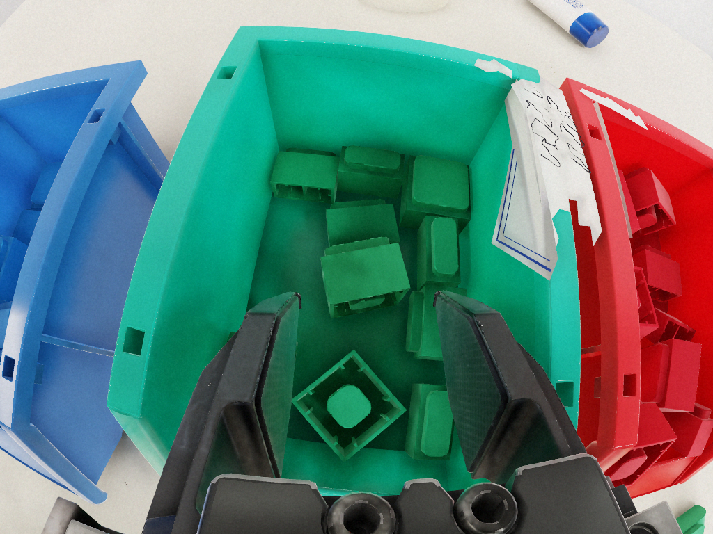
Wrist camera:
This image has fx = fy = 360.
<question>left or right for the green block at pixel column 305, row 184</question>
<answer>The green block at pixel column 305, row 184 lies to the gripper's left.</answer>
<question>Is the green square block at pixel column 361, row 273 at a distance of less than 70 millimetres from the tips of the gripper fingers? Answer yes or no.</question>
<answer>yes</answer>
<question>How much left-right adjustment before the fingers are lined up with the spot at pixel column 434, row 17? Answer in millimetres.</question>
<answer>The horizontal offset in the image from the tool tip to the spot at pixel column 434, row 17 is 66 millimetres right.</answer>
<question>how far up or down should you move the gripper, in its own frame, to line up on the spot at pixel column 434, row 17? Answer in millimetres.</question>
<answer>The up/down offset of the spot at pixel column 434, row 17 from the tool axis, in the gripper's own frame, is 130 millimetres up.</answer>
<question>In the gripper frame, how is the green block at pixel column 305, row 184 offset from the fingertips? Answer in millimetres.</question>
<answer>In gripper coordinates, the offset from the fingertips to the green block at pixel column 305, row 184 is 25 millimetres left, 18 millimetres up and 74 millimetres forward.</answer>
